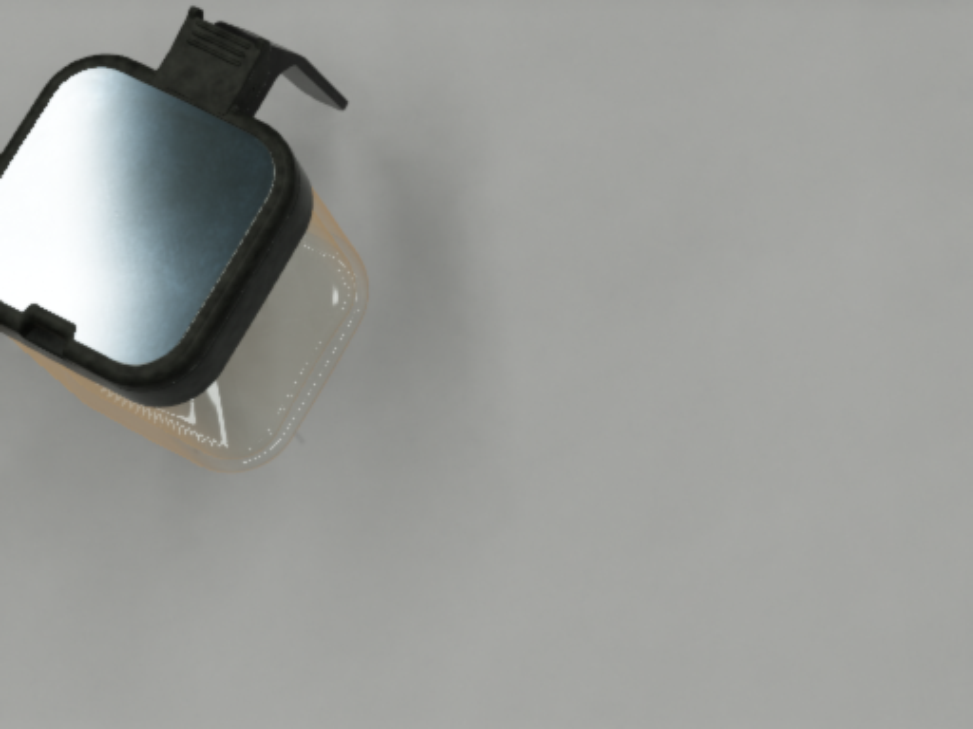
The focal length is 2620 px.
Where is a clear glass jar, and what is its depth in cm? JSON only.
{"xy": [107, 255], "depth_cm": 64.4}
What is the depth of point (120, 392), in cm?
64.6
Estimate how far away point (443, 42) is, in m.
0.744
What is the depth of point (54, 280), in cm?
64.5
